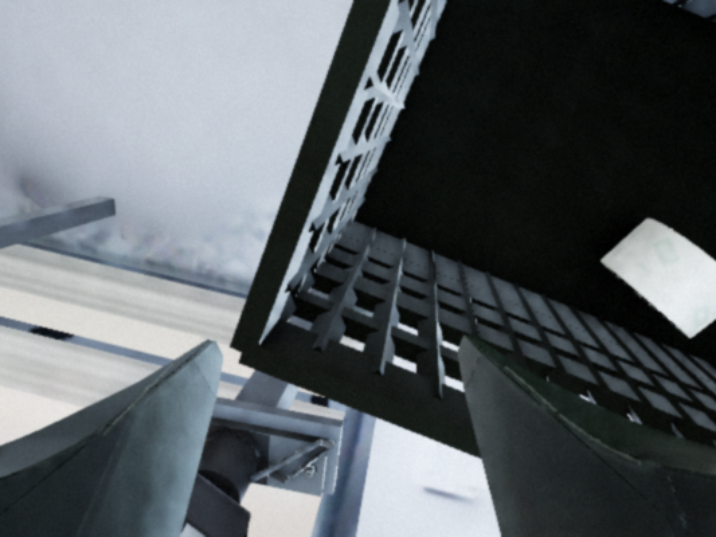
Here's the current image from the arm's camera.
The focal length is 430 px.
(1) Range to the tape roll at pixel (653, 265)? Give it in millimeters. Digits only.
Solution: 340
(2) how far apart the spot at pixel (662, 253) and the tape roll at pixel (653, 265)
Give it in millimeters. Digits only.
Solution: 12
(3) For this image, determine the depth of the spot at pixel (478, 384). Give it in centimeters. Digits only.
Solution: 12.5
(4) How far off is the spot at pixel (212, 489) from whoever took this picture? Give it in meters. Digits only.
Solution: 0.393
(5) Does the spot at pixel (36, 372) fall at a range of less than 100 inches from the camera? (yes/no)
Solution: yes
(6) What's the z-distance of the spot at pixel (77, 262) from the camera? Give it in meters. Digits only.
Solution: 1.391
